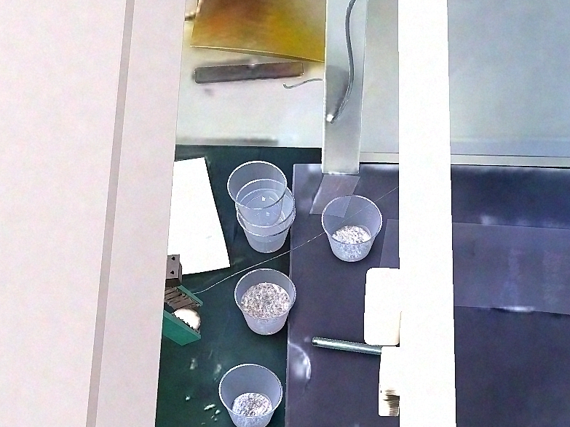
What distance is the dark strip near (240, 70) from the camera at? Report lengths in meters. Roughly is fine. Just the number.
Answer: 2.4
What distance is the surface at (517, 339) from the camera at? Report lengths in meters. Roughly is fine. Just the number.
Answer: 2.2
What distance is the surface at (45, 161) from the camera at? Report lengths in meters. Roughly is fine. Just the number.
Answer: 0.9
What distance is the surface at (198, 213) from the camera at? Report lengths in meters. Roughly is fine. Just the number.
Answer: 2.3
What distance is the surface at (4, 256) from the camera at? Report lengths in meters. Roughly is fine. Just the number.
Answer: 0.9
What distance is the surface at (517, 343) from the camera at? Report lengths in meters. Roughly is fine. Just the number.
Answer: 2.1
